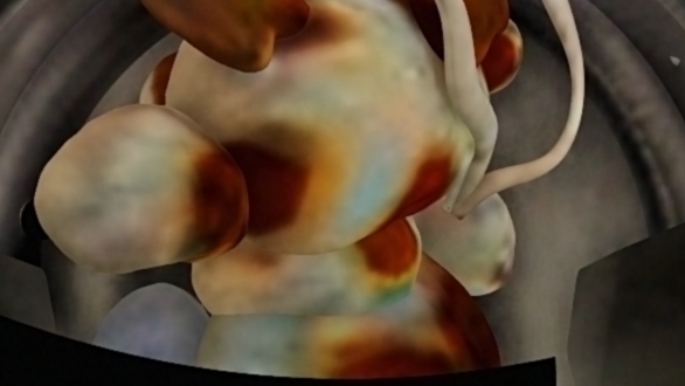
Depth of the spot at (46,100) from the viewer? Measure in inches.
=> about 5.0 in
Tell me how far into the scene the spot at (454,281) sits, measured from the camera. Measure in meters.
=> about 0.113 m
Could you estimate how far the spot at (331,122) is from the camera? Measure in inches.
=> about 3.6 in
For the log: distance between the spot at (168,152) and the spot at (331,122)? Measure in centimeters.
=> about 1.4 cm
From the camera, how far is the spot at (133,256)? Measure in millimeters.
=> about 88 mm
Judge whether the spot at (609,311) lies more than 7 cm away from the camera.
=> yes
